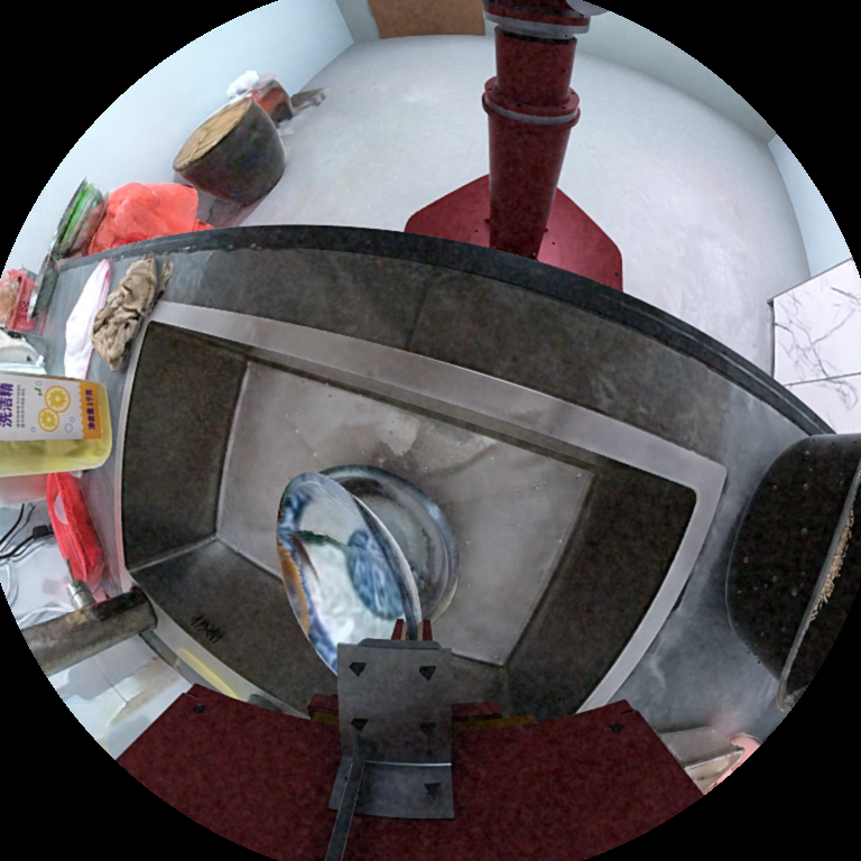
The metal tap at (133, 612): offset from the fingertips, in the hand frame (cm)?
left by 35.3 cm, then down by 11.3 cm, then forward by 7.7 cm

